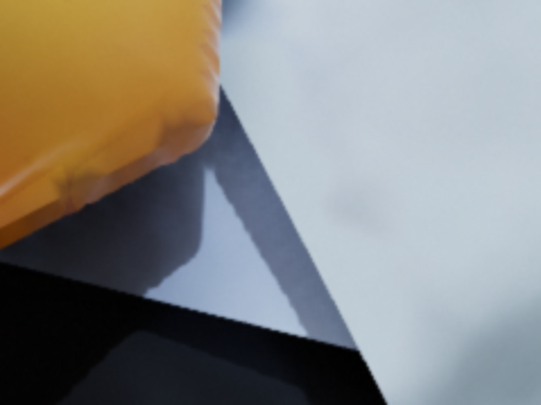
(1) how far between point x=270, y=184 and point x=490, y=207
(Unit: cm) Digits only.
Solution: 3
(2) Point x=503, y=98 is how far from the camera? (Unit: cm) Digits only.
Solution: 45
(3) How far from the camera would you say point x=270, y=184 is? (Unit: cm) Digits only.
Solution: 46
